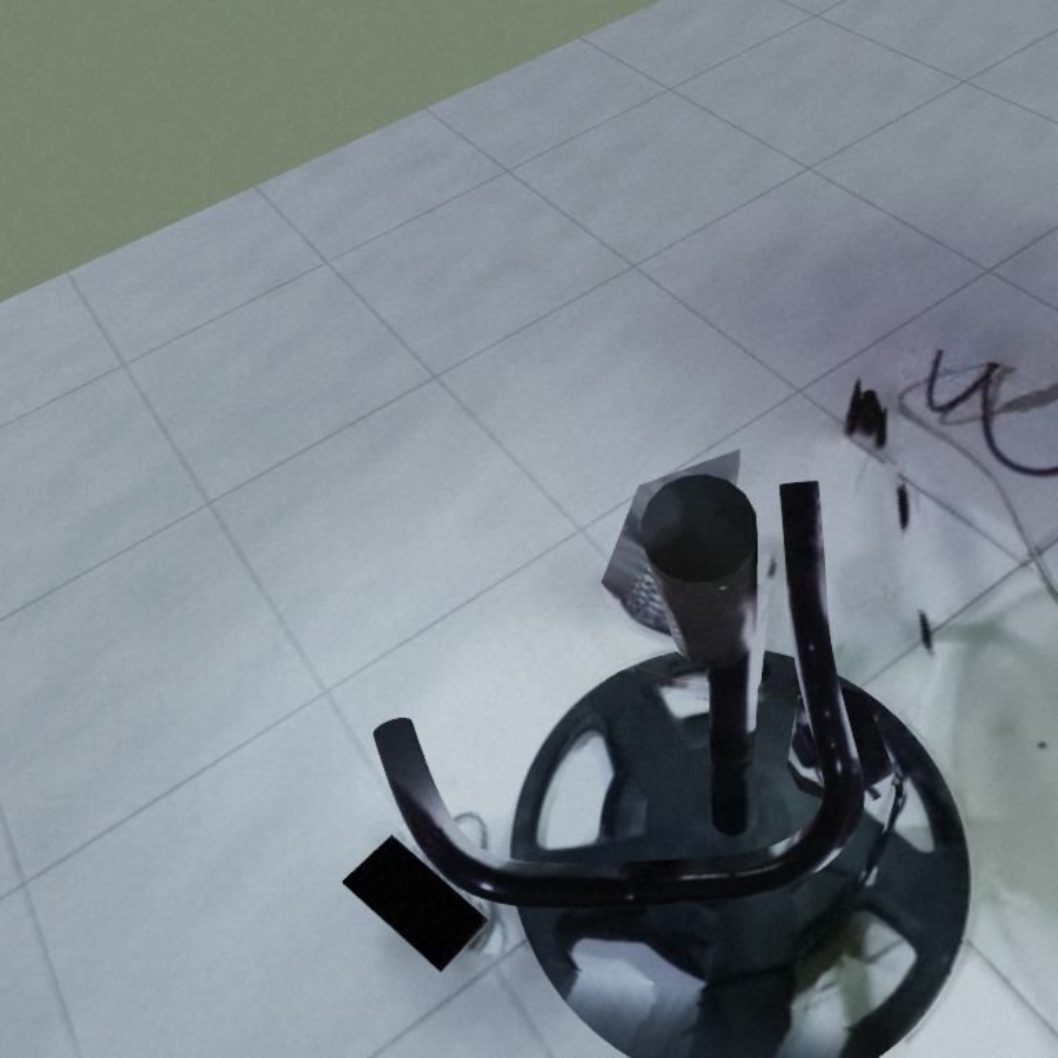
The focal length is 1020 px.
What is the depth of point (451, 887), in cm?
106.1
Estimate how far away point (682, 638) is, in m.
0.68
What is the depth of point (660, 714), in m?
1.14
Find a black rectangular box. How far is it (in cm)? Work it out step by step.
Location: (389, 871)
Edges: (367, 858), (464, 946)
Size in pixels = √((464 - 367)² + (946 - 858)²) = 131 px
True size ≈ 14.3 cm
Distance = focal length · true size / size in pixels = 1020 · 14.3 / 131 = 111.3 cm
